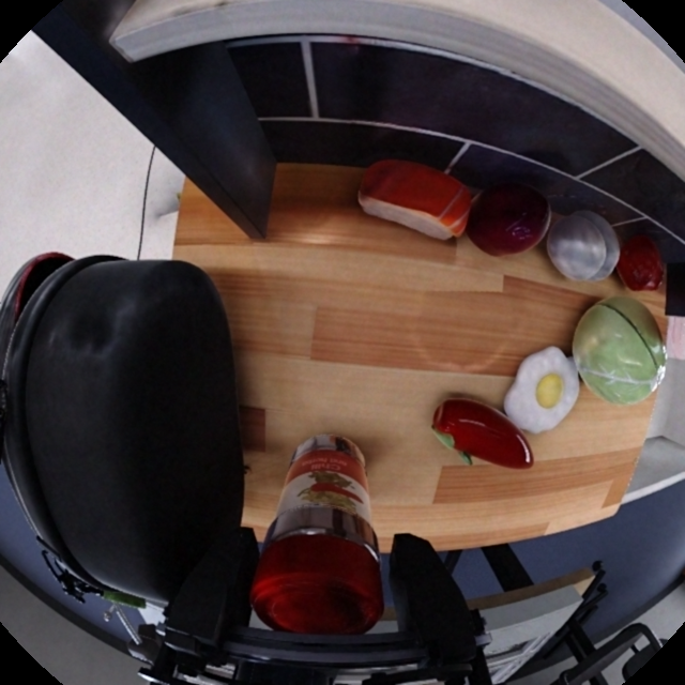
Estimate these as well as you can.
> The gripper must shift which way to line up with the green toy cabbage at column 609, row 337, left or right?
right
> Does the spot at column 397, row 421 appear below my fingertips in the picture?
no
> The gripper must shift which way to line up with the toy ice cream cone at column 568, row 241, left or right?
right
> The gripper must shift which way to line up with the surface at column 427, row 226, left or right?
right
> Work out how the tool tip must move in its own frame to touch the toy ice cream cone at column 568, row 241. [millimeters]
122 right, then 119 up, then 58 forward
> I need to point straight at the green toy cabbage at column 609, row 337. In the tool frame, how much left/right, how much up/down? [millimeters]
146 right, then 73 up
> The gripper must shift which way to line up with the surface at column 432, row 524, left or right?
right
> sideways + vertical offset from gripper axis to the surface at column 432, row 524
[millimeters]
68 right, then 65 down
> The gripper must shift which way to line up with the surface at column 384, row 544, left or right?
right
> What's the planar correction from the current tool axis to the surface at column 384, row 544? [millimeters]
36 right, then 80 down
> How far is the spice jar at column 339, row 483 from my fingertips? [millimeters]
30
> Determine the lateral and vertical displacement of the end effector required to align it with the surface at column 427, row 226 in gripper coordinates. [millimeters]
48 right, then 119 up
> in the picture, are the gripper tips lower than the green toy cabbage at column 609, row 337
yes
